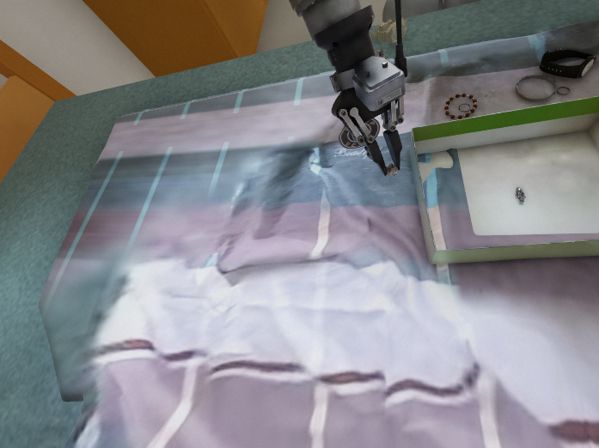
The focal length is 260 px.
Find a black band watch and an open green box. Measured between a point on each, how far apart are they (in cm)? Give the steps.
Black band watch: at (570, 74), depth ~ 44.3 cm
Open green box: at (556, 170), depth ~ 39.2 cm
Offset across the image ~ 18.5 cm
Depth offset = 44.3 - 39.2 = 5.1 cm
Distance = sqrt(offset across the image**2 + depth offset**2) = sqrt(18.5**2 + 5.1**2) = 19.2 cm
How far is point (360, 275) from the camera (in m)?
0.389
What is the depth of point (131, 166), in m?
0.652
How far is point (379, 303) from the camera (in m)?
0.371
